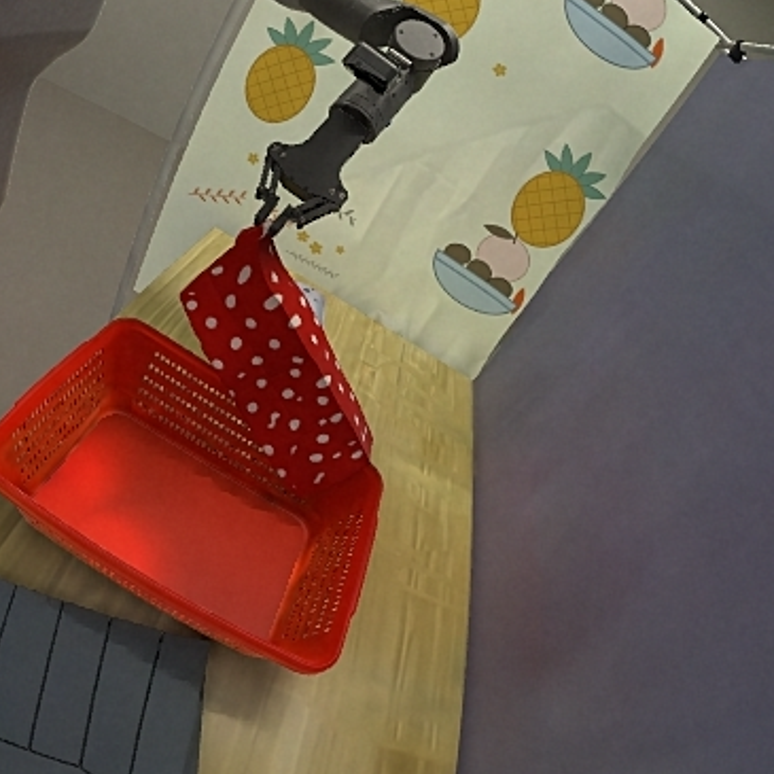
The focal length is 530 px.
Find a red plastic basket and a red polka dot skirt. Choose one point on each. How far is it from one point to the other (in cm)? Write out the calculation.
Red plastic basket: at (162, 512), depth ≈ 51.8 cm
Red polka dot skirt: at (321, 420), depth ≈ 53.9 cm
Difference across the image ≈ 19.5 cm
Depth difference = 53.9 − 51.8 = 2.1 cm
Straight-line distance = √(difference across the image² + depth difference²) = √(19.5² + 2.1²) = 19.6 cm
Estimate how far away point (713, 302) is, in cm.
49.9
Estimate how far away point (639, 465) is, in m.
0.50
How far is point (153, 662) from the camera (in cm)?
38.5
